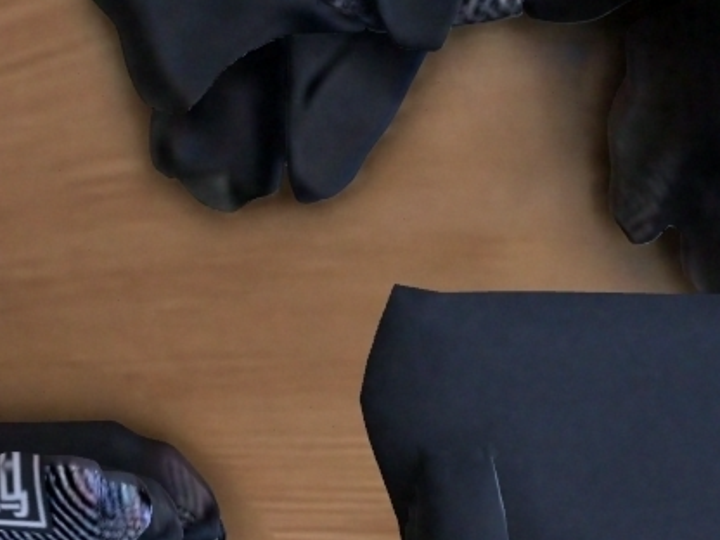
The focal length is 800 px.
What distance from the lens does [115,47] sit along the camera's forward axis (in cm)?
23.8

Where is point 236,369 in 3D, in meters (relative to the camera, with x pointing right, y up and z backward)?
(-0.039, -0.031, -0.251)

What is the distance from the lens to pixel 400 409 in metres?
0.081

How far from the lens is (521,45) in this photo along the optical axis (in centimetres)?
22.3

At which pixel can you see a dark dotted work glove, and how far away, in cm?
[514,438], 8.3 cm

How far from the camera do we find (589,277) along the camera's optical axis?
0.759ft

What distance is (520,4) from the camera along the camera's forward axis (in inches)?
7.98

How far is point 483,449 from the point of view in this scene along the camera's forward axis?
82 millimetres

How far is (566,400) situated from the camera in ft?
0.269

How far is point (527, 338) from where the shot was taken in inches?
3.14

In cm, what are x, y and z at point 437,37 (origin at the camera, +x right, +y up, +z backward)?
(1.9, 5.9, -19.8)
